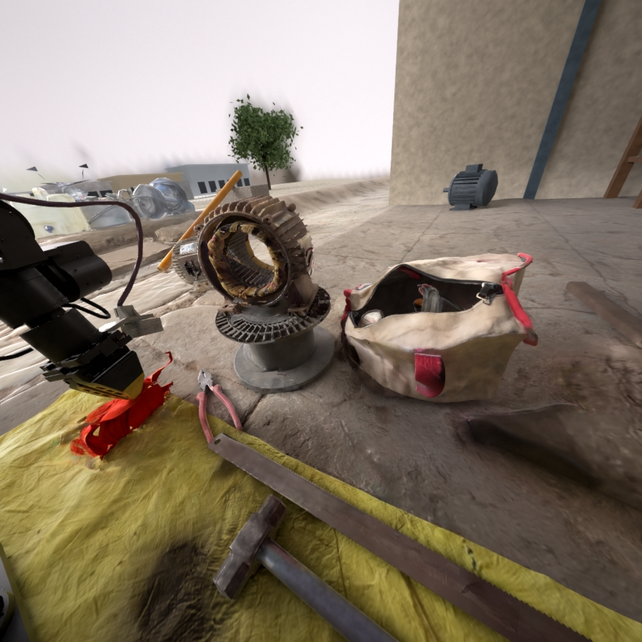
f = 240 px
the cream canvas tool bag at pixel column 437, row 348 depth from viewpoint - 11.7 inches
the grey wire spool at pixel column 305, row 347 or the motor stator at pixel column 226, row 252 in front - the motor stator
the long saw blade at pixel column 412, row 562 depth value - 9.5 inches
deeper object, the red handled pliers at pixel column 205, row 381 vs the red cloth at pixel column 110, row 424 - the red handled pliers
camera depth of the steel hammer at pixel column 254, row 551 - 9.7 inches
